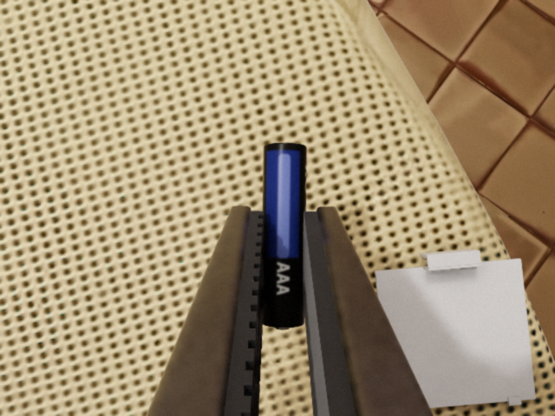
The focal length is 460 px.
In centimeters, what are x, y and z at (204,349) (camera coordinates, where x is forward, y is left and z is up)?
(6.2, 1.0, -1.9)

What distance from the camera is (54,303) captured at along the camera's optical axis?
0.173 m

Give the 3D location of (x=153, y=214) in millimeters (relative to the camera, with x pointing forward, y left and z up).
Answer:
(174, 47, -2)

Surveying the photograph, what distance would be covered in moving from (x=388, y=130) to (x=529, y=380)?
10.6 centimetres

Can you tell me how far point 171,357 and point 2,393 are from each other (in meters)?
0.151

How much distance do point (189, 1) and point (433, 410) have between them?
0.180m

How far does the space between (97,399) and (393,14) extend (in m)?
1.021

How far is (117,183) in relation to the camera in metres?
0.175

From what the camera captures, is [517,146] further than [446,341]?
Yes

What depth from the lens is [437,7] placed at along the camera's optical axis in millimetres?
1005

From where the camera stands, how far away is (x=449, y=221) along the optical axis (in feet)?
0.572

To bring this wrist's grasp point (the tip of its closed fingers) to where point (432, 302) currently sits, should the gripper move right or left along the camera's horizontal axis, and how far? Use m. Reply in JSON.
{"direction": "right", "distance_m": 0.056}

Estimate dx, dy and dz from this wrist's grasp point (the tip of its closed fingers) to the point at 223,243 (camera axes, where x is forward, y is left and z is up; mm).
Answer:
(-19, 12, 4)

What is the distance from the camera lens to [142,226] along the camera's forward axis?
17.4cm

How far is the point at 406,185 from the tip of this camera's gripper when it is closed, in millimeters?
84

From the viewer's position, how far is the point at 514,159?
993mm

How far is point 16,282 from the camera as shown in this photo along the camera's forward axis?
173 millimetres

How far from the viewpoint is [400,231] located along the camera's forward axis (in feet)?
0.571

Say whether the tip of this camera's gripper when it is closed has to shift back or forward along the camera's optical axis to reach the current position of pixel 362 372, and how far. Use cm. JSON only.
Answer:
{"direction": "back", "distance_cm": 5.0}

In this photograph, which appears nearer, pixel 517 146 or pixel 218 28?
pixel 218 28

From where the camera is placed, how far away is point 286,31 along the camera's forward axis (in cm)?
17.7

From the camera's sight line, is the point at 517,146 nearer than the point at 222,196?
No

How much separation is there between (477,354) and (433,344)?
1.7 centimetres

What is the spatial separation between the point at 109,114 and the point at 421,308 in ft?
0.453

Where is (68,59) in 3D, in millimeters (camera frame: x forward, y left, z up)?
(176, 80, 57)
